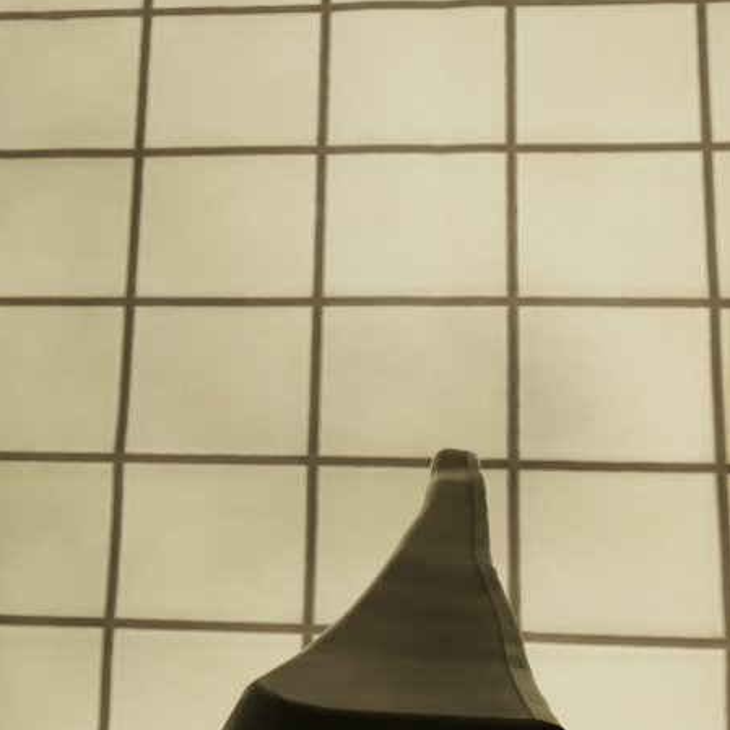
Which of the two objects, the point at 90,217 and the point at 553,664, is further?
the point at 90,217

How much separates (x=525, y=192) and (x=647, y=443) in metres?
0.07

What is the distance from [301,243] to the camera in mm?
204

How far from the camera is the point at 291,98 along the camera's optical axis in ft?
0.69

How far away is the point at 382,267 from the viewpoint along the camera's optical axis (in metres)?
0.20

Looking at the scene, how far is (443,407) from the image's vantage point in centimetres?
19.4

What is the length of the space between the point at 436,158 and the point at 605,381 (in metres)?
0.07

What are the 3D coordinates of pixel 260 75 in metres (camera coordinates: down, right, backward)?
(-0.075, -0.027, -0.211)

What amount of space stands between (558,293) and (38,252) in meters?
0.13

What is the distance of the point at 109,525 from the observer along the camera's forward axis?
0.642 ft

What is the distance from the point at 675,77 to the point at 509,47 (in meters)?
0.04

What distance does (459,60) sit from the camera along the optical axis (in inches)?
8.19

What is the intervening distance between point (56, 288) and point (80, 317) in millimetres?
10

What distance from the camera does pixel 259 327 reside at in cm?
20.1

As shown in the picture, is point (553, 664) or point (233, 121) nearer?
point (553, 664)

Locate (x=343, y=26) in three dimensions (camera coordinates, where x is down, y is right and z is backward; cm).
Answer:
(-8.8, -0.5, -21.2)

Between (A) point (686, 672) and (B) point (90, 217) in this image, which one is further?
(B) point (90, 217)

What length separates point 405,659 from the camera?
0.06 meters

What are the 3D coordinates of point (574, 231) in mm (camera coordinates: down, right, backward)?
(-33, 51, -199)

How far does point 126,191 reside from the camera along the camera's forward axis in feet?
0.69

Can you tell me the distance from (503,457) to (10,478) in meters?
0.12
